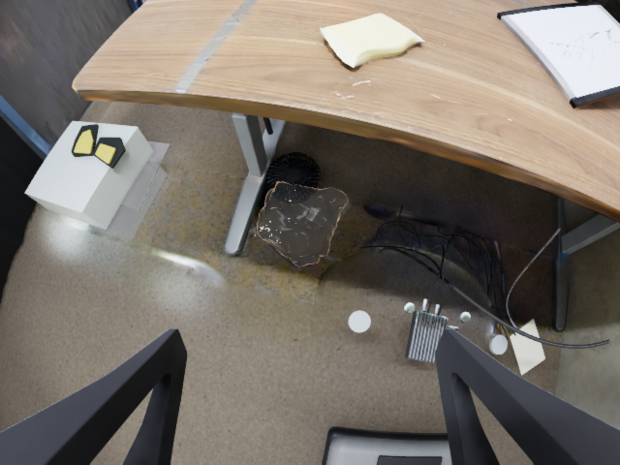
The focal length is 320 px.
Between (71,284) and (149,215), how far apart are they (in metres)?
0.488

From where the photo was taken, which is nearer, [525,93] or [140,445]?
[140,445]

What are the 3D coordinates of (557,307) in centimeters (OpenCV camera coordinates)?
(103.7, 31.5, 101.8)

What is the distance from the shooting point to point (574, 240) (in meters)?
1.019

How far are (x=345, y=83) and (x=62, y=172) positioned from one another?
4.482 ft

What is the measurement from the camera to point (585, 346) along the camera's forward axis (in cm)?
50.0

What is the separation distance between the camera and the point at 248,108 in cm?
31.2

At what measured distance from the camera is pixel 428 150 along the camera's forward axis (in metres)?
0.299

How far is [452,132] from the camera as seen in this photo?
28.5 cm

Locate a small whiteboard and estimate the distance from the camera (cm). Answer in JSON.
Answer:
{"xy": [563, 30], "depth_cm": 33.0}

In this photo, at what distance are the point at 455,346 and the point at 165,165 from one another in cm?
143.0

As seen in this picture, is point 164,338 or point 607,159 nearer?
point 164,338

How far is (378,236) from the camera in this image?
1.168 m

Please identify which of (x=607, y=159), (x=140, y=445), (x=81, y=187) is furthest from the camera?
(x=81, y=187)

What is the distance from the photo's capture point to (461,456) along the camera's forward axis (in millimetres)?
72

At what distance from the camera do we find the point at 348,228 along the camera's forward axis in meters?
1.181

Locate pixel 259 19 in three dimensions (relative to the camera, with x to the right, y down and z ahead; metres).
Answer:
(-0.068, -0.286, 0.356)

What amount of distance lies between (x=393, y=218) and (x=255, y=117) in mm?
634
